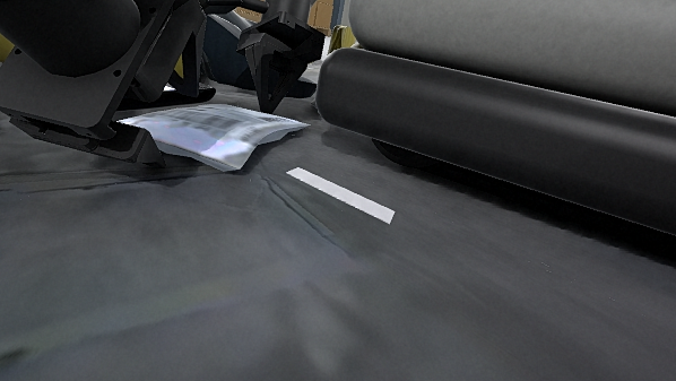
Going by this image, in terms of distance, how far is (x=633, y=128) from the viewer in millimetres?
232

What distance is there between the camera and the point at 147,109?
405mm

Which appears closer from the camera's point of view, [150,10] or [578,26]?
[150,10]

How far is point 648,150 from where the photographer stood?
0.23 meters

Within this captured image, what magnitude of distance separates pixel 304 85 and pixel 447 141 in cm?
38.6

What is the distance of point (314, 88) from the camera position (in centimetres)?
64.8

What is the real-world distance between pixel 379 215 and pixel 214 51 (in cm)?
44.6

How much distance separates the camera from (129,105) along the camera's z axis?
1.241 feet

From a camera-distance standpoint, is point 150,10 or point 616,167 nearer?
point 150,10

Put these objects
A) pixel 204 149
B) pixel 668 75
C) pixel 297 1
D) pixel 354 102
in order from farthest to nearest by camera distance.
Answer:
pixel 297 1 → pixel 354 102 → pixel 204 149 → pixel 668 75

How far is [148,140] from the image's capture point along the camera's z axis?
210 millimetres

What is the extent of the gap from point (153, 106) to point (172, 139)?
0.14 metres

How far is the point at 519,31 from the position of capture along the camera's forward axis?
25.0 cm

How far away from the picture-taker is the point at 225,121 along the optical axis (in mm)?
341

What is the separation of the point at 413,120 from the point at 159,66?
0.18 m

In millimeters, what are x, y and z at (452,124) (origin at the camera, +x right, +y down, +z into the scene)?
(84, -48, 278)

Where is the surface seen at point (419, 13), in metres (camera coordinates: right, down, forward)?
(0.059, -0.129, 0.276)
